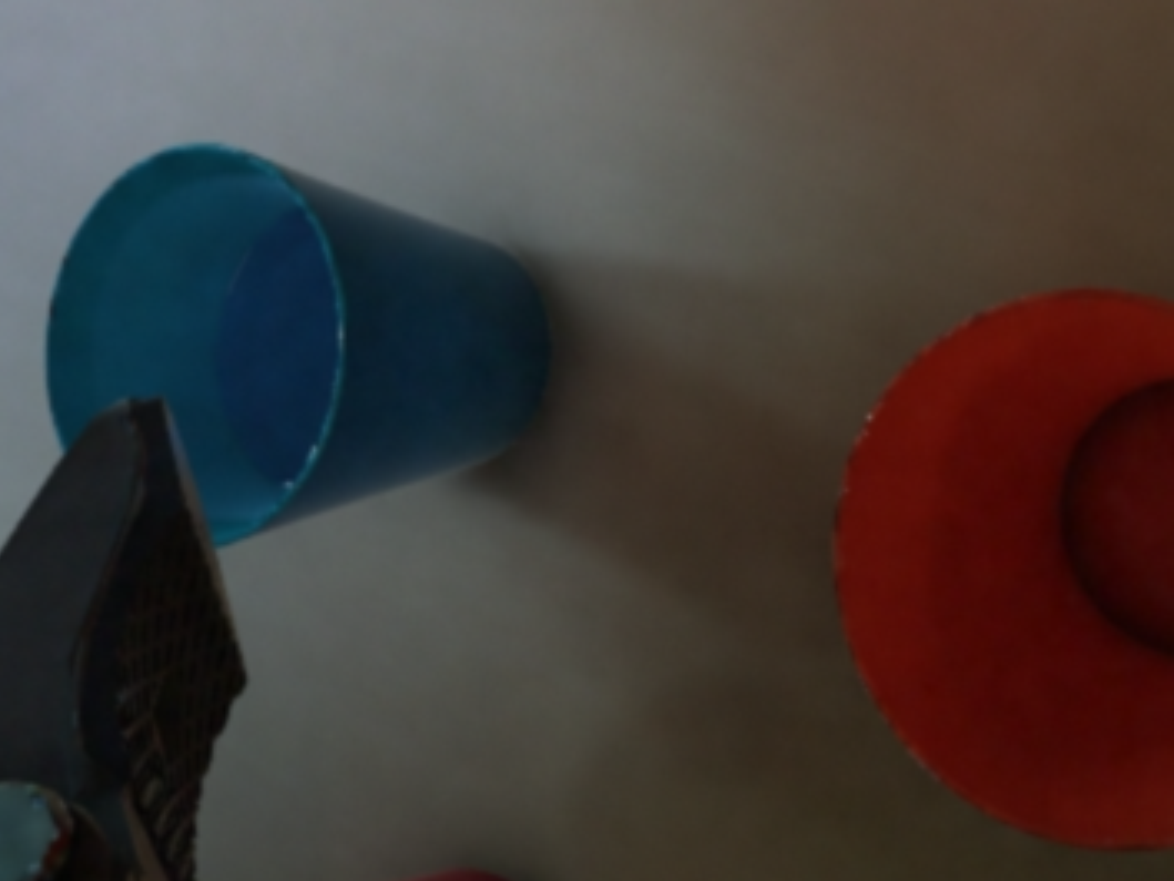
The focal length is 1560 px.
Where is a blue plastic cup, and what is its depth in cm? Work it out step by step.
Position in the image: (277, 407)
Edge pixels: (57, 285), (505, 450)
Size in the image = √((505 − 57)² + (450 − 285)²) = 477 px
True size ≈ 9.6 cm
Depth = focal length × true size ÷ size in the image = 1560 × 9.6 ÷ 477 = 31.4 cm
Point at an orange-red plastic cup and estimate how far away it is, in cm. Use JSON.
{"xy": [1059, 530], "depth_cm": 29.1}
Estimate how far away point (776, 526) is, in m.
0.321
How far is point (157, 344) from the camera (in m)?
0.322
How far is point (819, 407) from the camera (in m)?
0.319
